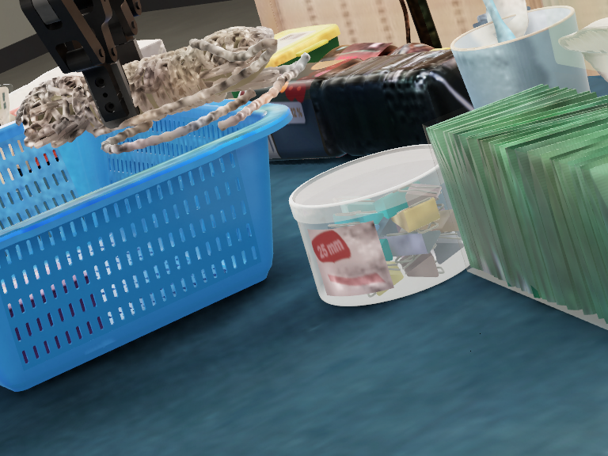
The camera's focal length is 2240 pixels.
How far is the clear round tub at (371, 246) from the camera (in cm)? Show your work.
Actual span ≈ 5.2 cm
Opposite edges: (374, 213), (395, 299)
Span in pixels = √((395 − 374)² + (299 − 213)²) = 89 px
Distance = focal length × actual span ÷ span in pixels = 2240 × 5.2 ÷ 89 = 130.9 cm
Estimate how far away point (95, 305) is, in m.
1.375
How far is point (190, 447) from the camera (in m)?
1.168
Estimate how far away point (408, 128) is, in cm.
160.0
